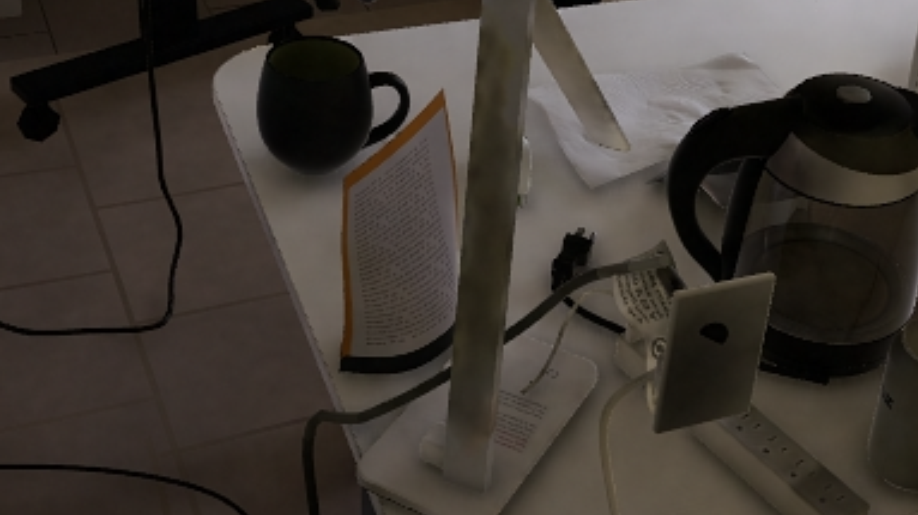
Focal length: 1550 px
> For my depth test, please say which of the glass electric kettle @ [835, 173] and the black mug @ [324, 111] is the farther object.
The black mug
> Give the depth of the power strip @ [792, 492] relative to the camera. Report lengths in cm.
Approx. 110.6 cm
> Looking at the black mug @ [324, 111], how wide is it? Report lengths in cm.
Approx. 14.0 cm
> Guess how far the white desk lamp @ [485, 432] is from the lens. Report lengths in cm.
Approx. 108.4 cm
